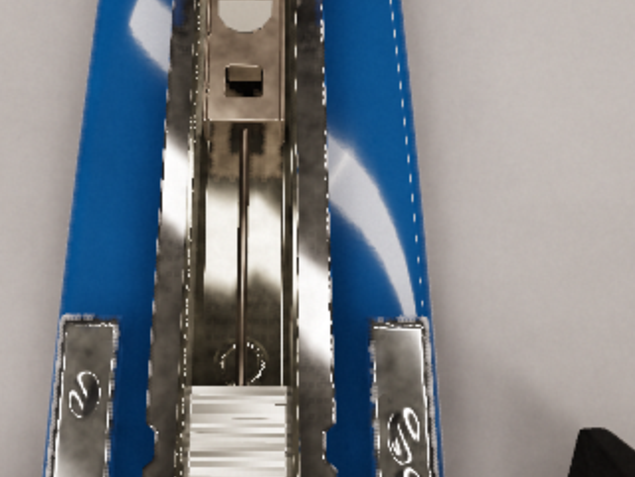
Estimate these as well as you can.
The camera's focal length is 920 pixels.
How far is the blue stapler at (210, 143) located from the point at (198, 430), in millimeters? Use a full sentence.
The distance from the blue stapler at (210, 143) to the point at (198, 430) is 42 mm.
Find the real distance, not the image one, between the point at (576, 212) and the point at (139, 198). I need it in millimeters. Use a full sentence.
distance from the point at (576, 212) to the point at (139, 198) is roughly 72 mm
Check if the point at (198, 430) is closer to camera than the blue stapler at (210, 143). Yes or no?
Yes
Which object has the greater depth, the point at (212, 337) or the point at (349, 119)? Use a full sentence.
Of the point at (212, 337) and the point at (349, 119), the camera is farther from the point at (349, 119).
